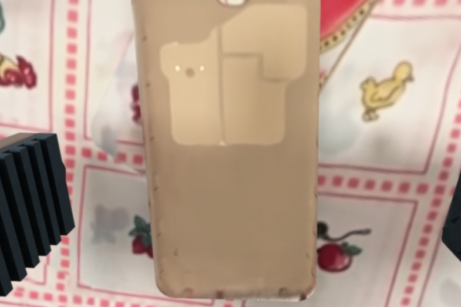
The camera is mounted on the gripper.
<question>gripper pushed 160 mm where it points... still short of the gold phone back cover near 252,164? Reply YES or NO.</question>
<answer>NO</answer>
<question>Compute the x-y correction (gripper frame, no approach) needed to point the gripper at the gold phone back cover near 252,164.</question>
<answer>You'd move 1 mm left and 19 mm down.</answer>
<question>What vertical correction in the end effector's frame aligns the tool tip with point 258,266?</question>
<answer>For the arm to point straight at point 258,266, its up/down shift in the tool frame is 69 mm down.</answer>
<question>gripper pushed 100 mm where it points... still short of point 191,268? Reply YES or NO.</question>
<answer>NO</answer>
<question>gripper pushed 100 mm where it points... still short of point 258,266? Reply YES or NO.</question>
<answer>NO</answer>
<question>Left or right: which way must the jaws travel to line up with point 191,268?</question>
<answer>I'd say left.</answer>
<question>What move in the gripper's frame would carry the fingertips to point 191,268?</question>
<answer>It's 30 mm left, 71 mm down and 60 mm forward.</answer>
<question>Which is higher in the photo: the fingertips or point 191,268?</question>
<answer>The fingertips are higher in the photo.</answer>
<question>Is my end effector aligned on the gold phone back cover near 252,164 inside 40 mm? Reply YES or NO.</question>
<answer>YES</answer>
